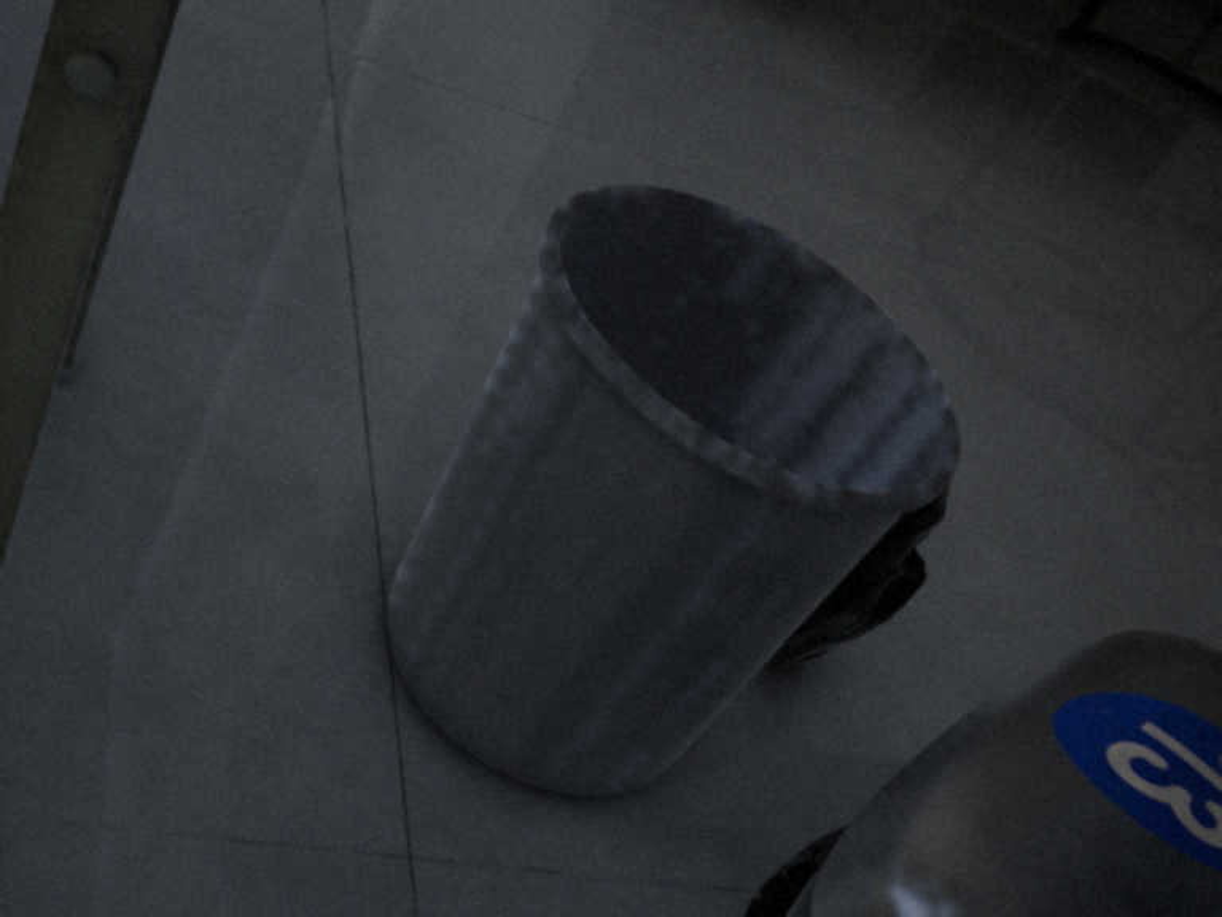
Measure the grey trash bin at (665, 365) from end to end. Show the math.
Real size ≈ 31.5 cm
Edges: (412, 691), (832, 266)
Apparent size = √((832 - 412)² + (691 - 266)²) = 598 px
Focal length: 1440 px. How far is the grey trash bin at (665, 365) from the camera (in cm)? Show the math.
Distance from the camera = focal length · real size / apparent size = 1440 · 31.5 / 598 = 75.9 cm
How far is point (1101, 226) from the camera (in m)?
1.901
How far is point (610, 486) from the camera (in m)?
0.624
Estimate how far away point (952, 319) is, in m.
1.445
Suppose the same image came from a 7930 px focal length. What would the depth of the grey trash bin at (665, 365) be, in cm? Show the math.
Distance from the camera = focal length · real size / apparent size = 7930 · 31.5 / 598 = 417.7 cm
